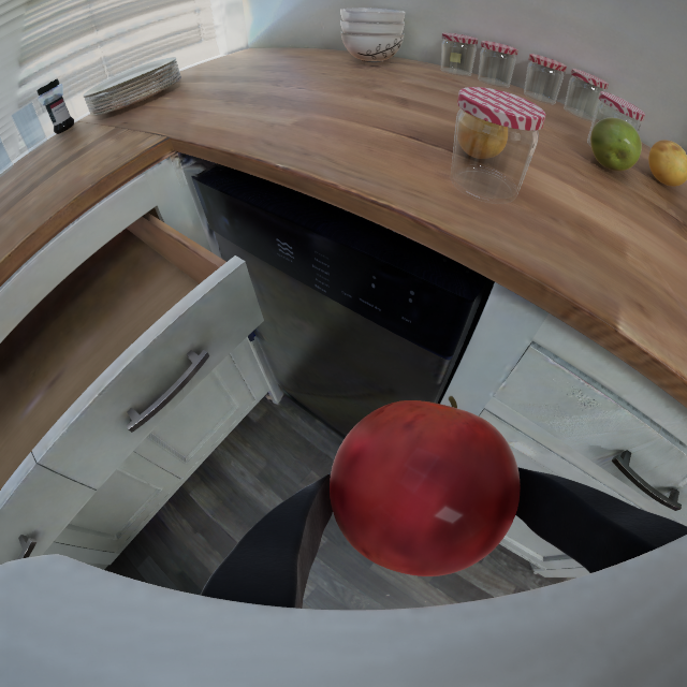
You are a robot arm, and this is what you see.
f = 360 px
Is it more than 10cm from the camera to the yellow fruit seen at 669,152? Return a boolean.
true
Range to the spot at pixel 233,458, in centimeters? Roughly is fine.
around 109cm
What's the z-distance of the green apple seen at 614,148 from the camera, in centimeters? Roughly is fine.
around 34cm
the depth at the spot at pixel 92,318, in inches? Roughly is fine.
around 20in
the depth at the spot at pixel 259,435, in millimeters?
around 1133mm
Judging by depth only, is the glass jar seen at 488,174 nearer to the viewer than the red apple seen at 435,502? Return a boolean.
false
